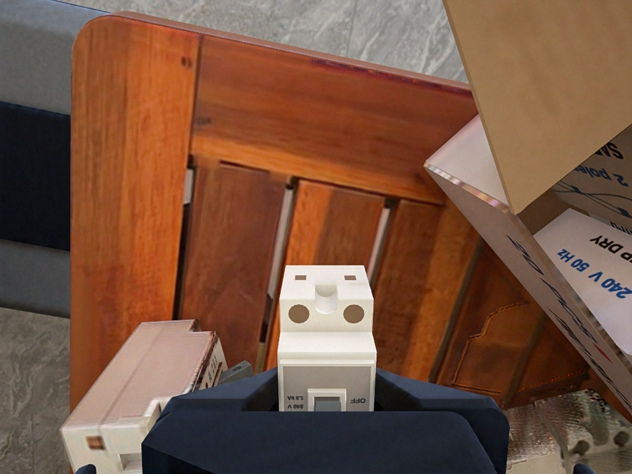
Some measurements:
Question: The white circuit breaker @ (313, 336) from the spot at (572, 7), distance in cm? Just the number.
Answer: 12.0

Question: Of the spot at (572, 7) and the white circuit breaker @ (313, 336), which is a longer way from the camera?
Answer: white circuit breaker @ (313, 336)

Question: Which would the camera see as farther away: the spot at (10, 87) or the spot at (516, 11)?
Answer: spot at (10, 87)

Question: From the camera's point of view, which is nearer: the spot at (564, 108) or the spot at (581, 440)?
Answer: spot at (564, 108)

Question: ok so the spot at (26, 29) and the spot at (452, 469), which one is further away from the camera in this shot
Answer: spot at (26, 29)

